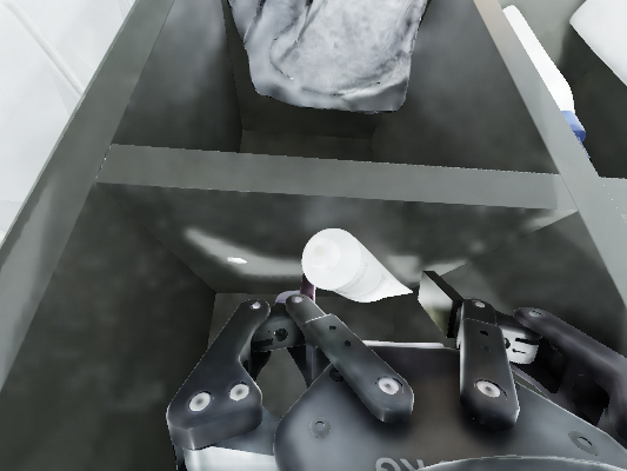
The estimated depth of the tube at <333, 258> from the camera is 0.11 m.
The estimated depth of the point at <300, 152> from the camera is 0.36 m.
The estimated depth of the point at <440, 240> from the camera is 0.14 m.
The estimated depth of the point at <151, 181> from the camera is 0.09 m.
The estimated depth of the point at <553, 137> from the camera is 0.13 m.
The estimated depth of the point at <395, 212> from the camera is 0.11 m.
